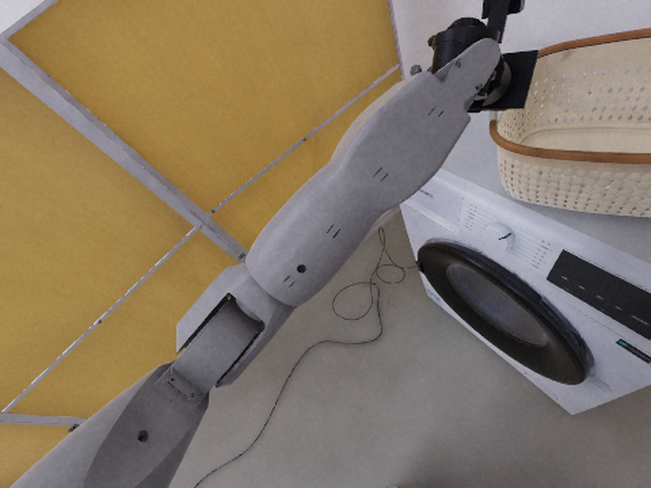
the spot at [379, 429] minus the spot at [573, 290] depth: 66.1 cm.
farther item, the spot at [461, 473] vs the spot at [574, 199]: The spot at [461, 473].
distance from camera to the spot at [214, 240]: 119.7 cm.
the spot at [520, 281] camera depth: 64.6 cm.
